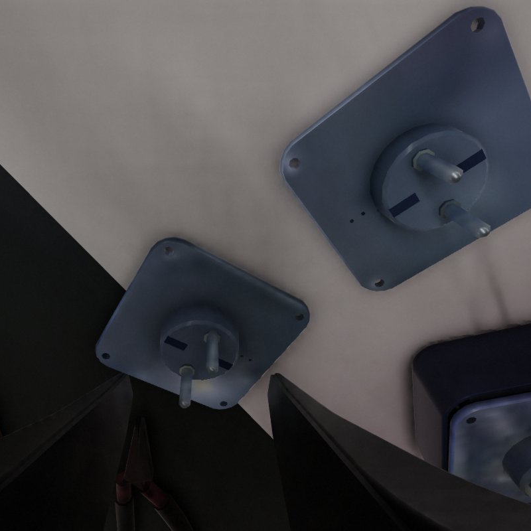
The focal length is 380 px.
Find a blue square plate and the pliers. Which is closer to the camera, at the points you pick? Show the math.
Blue square plate: pixel (391, 147), depth ≈ 10.6 cm
Pliers: pixel (141, 450), depth ≈ 17.0 cm
Comparison: 10.6 < 17.0
Closer to the camera: blue square plate
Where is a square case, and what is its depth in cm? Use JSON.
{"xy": [450, 376], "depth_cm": 13.3}
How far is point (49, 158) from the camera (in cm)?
11.3
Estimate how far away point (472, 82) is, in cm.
10.0
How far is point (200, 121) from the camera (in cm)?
10.7
